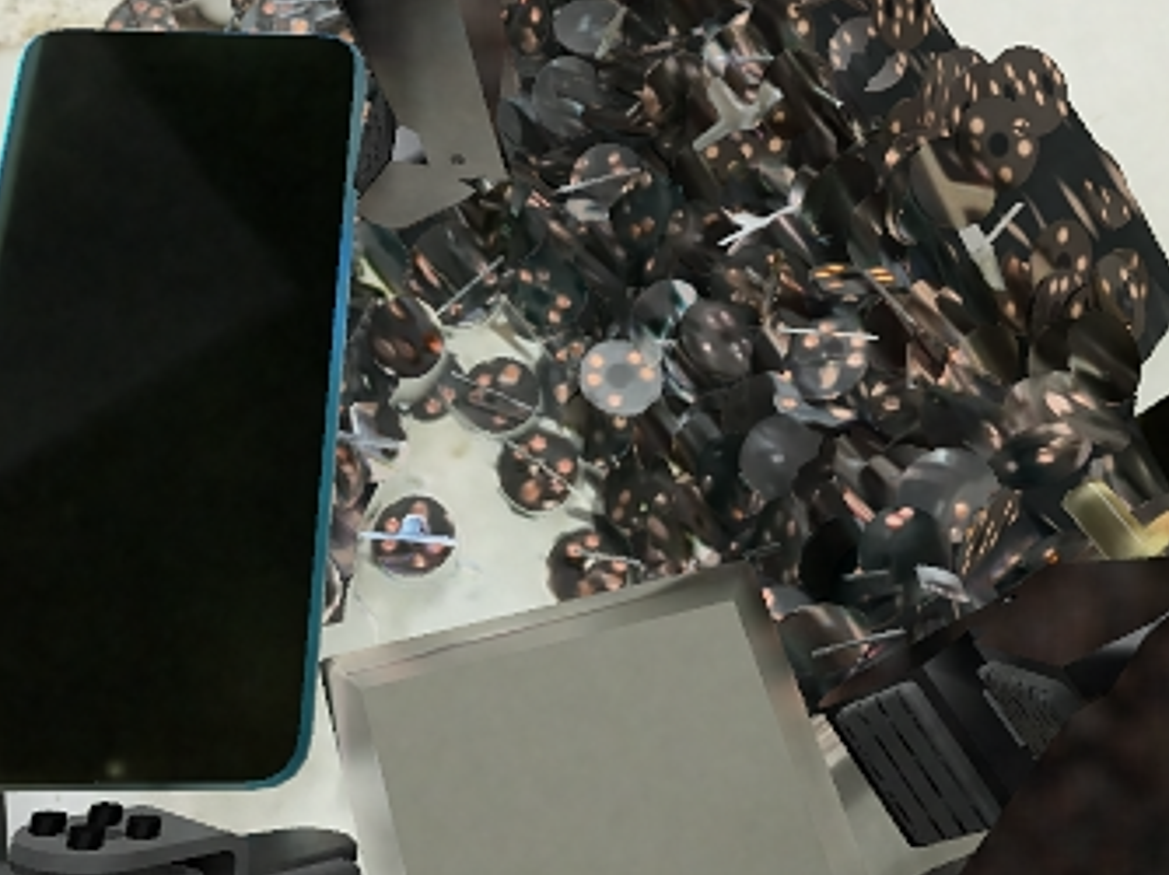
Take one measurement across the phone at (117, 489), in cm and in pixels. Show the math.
Real size: about 15.9 cm
Edges: (93, 790), (156, 31)
Size in pixels = sqrt((156 - 93)^2 + (790 - 31)^2) = 762 px
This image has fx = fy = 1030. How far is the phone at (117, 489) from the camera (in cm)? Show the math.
Depth = focal length * real size / size in pixels = 1030 * 15.9 / 762 = 21.5 cm
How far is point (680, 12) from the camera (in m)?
0.330
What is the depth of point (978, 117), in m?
0.276
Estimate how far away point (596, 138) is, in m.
0.348
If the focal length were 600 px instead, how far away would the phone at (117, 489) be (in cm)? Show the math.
Depth = focal length * real size / size in pixels = 600 * 15.9 / 762 = 12.5 cm
